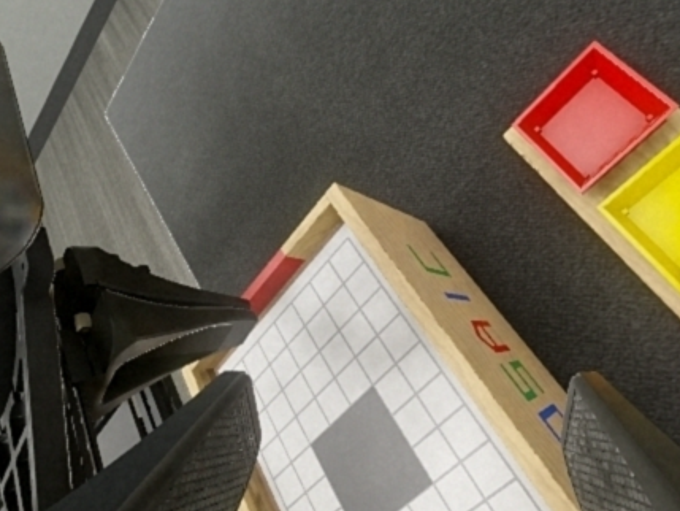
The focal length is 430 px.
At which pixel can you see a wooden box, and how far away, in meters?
[528, 422], 0.153 meters

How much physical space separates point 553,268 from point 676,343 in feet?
0.237

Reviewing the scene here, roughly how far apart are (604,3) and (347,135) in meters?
0.194

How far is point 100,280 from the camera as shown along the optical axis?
0.173 meters

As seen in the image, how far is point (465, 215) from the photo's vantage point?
0.271 meters

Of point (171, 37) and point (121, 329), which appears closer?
point (121, 329)

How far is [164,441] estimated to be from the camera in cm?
7.4

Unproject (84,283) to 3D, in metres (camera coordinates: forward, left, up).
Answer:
(0.167, 0.084, -0.010)

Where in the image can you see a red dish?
(576, 130)

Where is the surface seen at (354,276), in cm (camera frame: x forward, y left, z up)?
(21.9, -1.1, -1.1)

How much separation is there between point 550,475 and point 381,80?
0.294m

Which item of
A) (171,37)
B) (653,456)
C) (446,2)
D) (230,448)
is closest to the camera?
(653,456)

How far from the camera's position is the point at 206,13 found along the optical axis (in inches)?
20.00

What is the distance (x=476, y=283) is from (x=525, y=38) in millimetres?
159

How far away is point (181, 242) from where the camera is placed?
48.0 centimetres

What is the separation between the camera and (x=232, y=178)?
1.441 feet

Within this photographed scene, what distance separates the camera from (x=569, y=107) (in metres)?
0.225

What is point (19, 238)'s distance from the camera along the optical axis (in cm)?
9.6

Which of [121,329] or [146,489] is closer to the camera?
[146,489]
